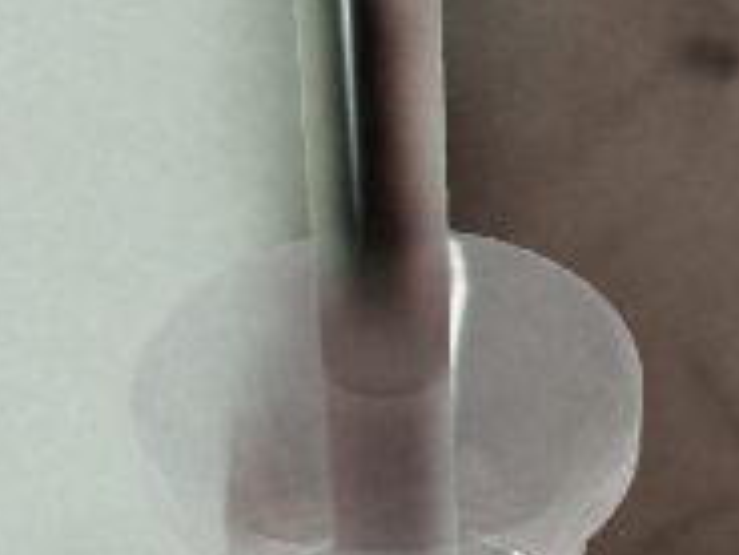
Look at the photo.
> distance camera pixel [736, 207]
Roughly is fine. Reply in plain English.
About 3 inches.
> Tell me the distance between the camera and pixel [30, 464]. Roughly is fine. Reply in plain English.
The camera is 4 inches from pixel [30, 464].
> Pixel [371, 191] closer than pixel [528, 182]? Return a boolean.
True
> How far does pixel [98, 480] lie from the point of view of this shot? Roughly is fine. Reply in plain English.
I'd estimate 4 inches.
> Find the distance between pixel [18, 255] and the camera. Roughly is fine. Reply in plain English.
4 inches.
